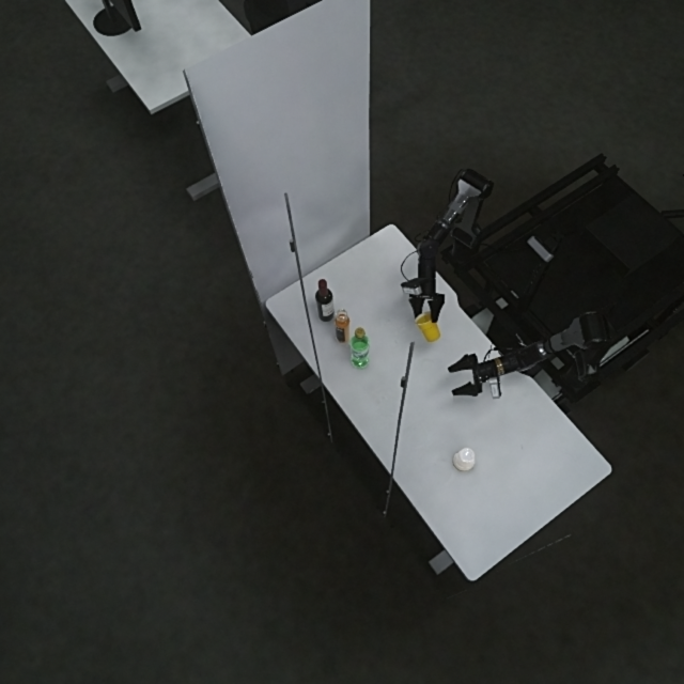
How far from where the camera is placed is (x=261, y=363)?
306.9 centimetres

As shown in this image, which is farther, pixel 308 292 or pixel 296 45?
pixel 308 292

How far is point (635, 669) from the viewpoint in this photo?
2477mm

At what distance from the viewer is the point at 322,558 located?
105.75 inches

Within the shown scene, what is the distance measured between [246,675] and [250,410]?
3.611 feet

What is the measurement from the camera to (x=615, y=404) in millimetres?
2928

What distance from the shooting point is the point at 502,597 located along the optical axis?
8.529ft

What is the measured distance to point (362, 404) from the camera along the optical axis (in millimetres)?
2177

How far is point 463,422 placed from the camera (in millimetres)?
2139

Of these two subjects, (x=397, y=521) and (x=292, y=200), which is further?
(x=397, y=521)

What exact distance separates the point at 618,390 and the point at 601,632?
41.47 inches

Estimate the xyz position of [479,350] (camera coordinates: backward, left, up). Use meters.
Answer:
(-2.248, -0.487, -0.028)

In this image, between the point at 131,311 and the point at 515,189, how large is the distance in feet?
6.992

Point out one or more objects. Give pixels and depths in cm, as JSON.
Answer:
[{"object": "dark wine bottle", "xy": [327, 313], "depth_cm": 225.1}, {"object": "green plastic soda bottle", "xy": [361, 359], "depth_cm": 215.7}]

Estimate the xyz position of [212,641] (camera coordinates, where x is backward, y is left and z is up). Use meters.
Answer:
(-2.565, 0.525, -1.212)

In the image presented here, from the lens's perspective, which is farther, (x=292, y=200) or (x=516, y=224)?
(x=516, y=224)

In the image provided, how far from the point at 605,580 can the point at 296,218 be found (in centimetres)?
193.2

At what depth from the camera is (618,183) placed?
2.540 meters
